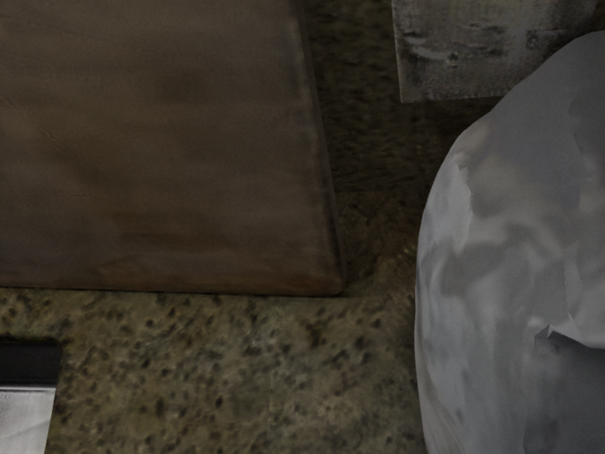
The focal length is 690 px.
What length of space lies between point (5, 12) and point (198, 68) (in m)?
0.105

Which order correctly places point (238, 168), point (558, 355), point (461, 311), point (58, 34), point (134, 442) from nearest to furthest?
1. point (558, 355)
2. point (461, 311)
3. point (58, 34)
4. point (238, 168)
5. point (134, 442)

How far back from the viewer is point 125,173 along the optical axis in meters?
0.463

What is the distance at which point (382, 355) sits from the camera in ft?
1.769

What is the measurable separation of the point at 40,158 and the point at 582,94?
1.108 feet

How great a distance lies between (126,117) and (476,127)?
0.680 ft

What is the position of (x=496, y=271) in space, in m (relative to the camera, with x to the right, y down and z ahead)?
(0.090, 0.021, 0.319)

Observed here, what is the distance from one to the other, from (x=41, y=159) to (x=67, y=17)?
130 mm

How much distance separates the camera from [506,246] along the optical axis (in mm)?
314

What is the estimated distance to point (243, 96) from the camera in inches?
15.51

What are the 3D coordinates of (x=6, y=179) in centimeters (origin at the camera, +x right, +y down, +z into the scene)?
(-20.9, -3.4, 48.7)

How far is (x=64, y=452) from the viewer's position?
54.5cm

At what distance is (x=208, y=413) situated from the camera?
54.1 centimetres

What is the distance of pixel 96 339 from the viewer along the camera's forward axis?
58.5cm

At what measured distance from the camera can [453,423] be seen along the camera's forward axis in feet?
1.291

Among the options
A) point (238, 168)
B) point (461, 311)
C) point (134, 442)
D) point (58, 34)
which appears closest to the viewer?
point (461, 311)

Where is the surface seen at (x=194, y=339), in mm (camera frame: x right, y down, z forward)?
(-90, 93, 571)

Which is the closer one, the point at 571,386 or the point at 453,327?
the point at 571,386

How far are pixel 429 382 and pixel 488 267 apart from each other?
0.387 feet

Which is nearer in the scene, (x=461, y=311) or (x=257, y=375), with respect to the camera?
(x=461, y=311)

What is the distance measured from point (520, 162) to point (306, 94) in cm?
12.8

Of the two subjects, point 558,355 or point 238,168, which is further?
point 238,168

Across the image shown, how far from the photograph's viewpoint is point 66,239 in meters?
0.541
